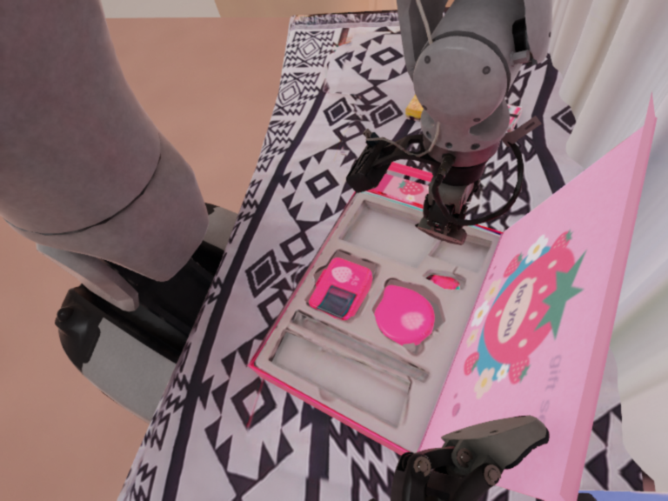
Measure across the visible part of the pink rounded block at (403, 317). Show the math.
Actual size ≈ 7.1 cm
Edge pixels: (391, 339), (418, 294)
Size in the image = sqrt((418 - 391)^2 + (339 - 294)^2) = 52 px
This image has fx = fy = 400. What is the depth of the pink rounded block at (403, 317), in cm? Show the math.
Depth = focal length * actual size / size in the image = 400 * 7.1 / 52 = 54.6 cm
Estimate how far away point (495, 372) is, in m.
0.362
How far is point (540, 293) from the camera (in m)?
0.361
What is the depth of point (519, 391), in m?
0.310
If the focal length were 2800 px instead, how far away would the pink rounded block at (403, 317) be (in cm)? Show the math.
Depth = focal length * actual size / size in the image = 2800 * 7.1 / 52 = 382.3 cm
